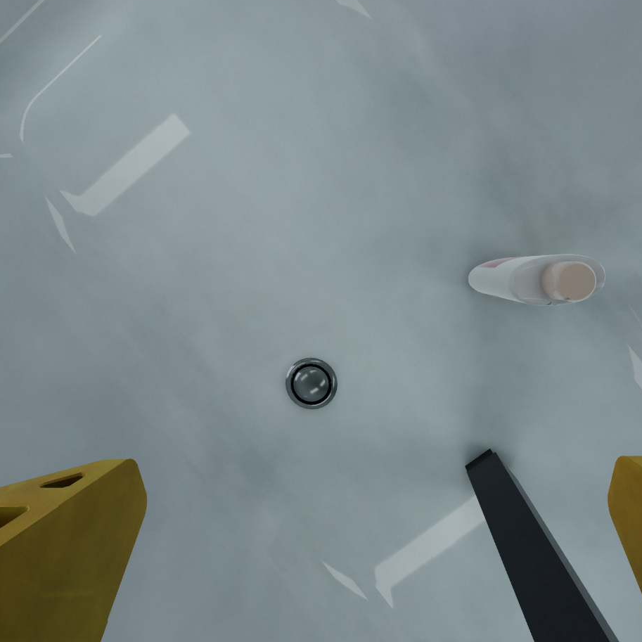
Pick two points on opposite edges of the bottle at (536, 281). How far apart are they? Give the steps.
Real size ≈ 4.1 cm
Endpoints: (535, 256), (538, 305)
Apparent size = √((538 - 535)² + (305 - 256)²) = 49 px
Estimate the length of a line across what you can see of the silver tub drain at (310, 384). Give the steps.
Real size ≈ 4.3 cm
Endpoints: (303, 399), (318, 368)
Apparent size = √((318 - 303)² + (399 - 368)²) = 34 px
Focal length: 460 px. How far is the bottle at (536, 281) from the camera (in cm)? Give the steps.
Depth = focal length × real size / apparent size = 460 × 4.1 / 49 = 38.5 cm
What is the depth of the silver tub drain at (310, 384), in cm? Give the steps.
Depth = focal length × real size / apparent size = 460 × 4.3 / 34 = 58.2 cm
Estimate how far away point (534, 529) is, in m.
0.39
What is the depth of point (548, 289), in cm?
34.6
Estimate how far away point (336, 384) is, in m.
0.57
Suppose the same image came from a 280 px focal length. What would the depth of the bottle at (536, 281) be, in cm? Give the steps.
Depth = focal length × real size / apparent size = 280 × 4.1 / 49 = 23.4 cm
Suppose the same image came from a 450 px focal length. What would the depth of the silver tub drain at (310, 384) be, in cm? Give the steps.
Depth = focal length × real size / apparent size = 450 × 4.3 / 34 = 56.9 cm
